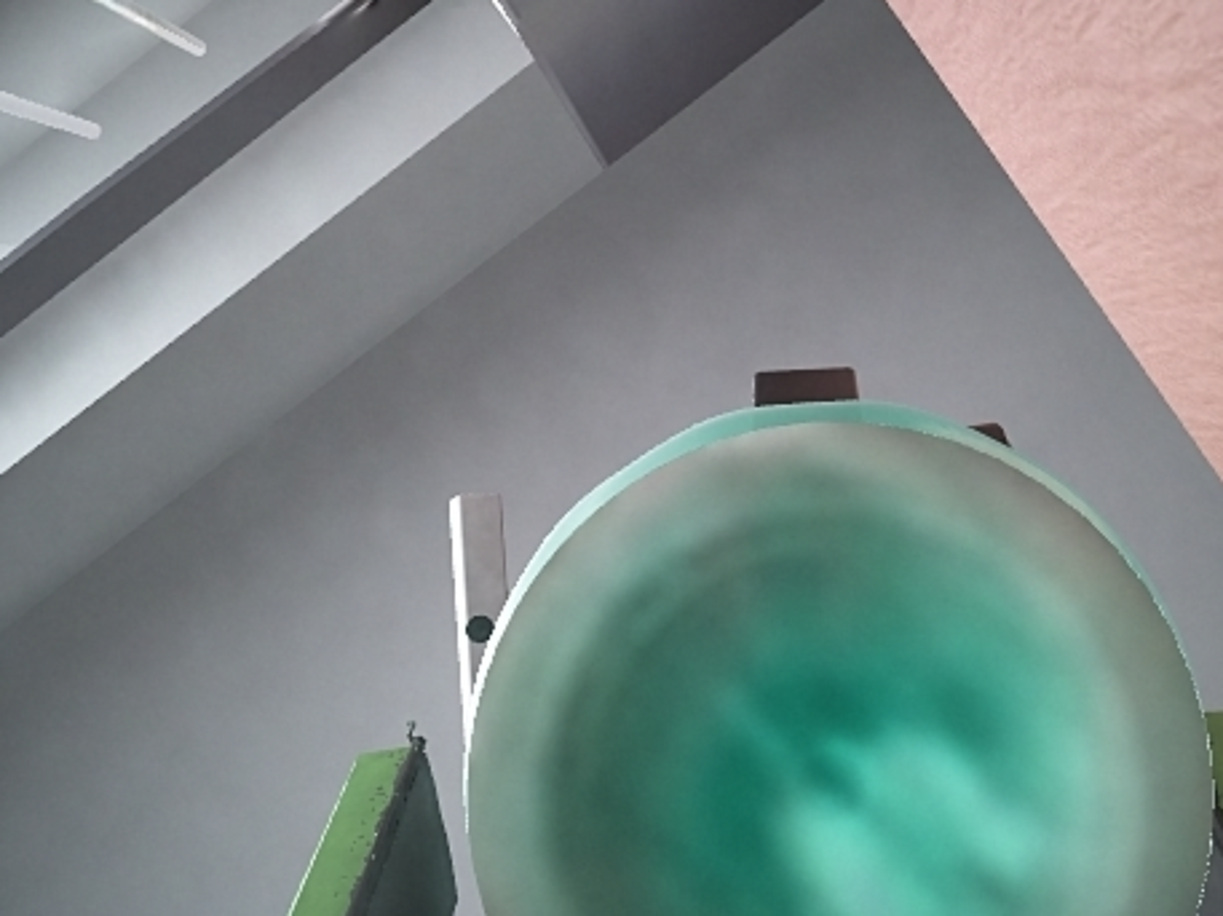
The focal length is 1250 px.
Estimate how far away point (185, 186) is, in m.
1.165
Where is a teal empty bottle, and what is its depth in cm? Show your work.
Location: (737, 751)
Edges: (466, 787), (1211, 787)
Apparent size = 1211 - 466 = 745 px
True size ≈ 7.2 cm
Distance from the camera = focal length * true size / apparent size = 1250 * 7.2 / 745 = 12.1 cm
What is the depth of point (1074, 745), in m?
0.120
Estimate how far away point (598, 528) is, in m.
0.123
